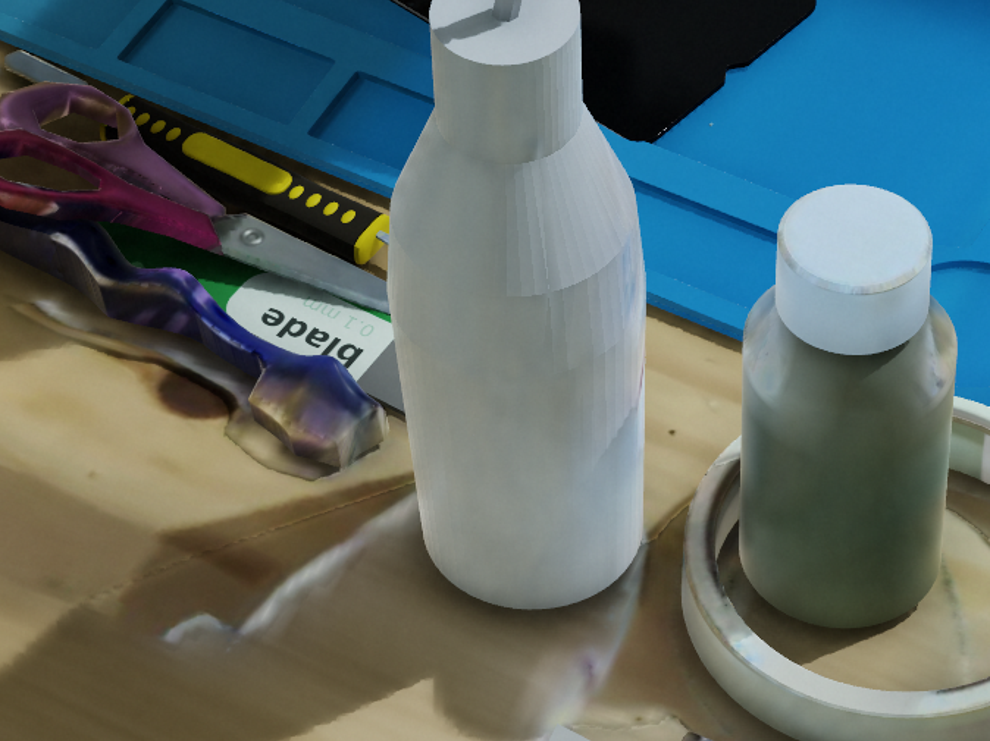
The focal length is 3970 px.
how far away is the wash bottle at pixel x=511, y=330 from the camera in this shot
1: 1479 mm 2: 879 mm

2

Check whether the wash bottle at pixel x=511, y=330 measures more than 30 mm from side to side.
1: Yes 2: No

1

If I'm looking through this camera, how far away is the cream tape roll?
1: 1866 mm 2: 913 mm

2

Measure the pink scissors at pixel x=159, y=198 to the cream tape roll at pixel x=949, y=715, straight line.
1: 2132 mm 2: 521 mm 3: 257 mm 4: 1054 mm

3

